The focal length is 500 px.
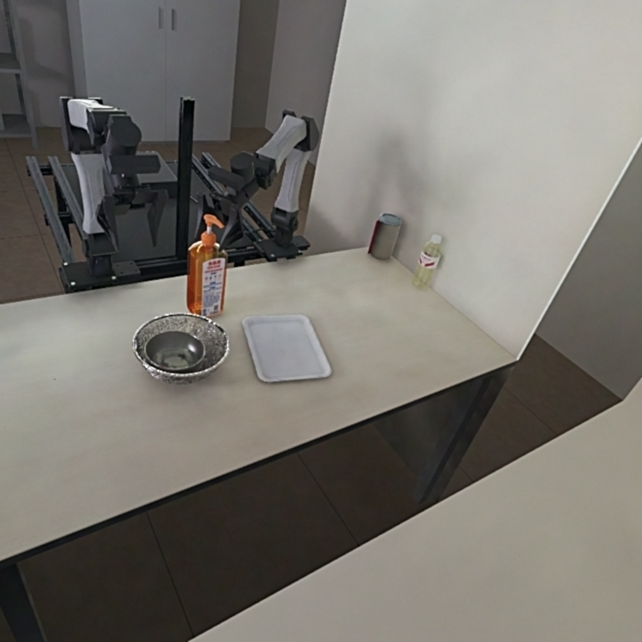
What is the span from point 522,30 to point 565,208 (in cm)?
47.1

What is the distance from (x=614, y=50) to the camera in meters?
1.114

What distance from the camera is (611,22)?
3.637 feet

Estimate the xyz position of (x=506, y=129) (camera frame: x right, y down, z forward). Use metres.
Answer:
(0.511, -0.527, 1.375)

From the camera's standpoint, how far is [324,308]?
1517mm

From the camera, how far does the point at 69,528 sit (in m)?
0.856

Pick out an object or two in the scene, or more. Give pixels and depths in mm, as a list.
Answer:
- large silver container (194, 330): 1259 mm
- orange soap bottle (213, 267): 1280 mm
- grey cylindrical container (382, 252): 1800 mm
- white tray (280, 348): 1327 mm

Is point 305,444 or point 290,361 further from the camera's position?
point 290,361

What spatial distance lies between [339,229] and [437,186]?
0.579m

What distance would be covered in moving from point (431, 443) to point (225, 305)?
98.1 cm

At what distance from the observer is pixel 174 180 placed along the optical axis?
5.974 ft

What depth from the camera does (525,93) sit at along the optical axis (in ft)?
4.291

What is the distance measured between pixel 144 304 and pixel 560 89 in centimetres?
120.7

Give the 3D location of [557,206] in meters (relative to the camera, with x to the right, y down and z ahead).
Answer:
(0.616, -0.297, 1.296)

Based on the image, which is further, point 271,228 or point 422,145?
point 271,228

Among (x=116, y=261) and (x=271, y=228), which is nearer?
(x=116, y=261)

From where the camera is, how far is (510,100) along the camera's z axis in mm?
1348

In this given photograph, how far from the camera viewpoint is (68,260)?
142.7cm
